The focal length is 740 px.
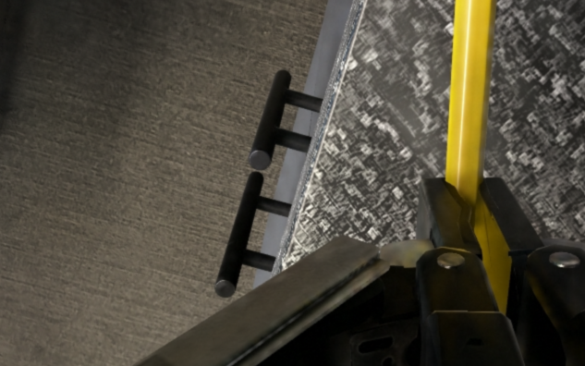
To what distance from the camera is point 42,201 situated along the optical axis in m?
1.23

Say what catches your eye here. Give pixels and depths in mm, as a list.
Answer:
- yellow pencil (466,82): 153 mm

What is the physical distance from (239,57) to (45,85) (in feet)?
1.00

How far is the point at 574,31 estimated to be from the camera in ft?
0.70

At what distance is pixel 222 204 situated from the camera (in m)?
1.21

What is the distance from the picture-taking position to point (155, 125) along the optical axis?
115.9 cm

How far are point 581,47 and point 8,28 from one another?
3.448ft

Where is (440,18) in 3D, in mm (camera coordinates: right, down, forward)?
(43, -48, 214)

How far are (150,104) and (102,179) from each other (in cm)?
15.6

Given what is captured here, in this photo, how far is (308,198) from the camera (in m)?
0.24

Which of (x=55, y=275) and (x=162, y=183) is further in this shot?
(x=55, y=275)

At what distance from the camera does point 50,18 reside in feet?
3.62

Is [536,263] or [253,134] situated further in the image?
[253,134]

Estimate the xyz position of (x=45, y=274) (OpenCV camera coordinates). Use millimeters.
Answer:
(-423, 158, 1283)

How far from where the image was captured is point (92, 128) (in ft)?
3.83

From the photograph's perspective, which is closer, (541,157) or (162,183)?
(541,157)

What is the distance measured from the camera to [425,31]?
215 mm

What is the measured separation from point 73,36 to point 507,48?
993 millimetres
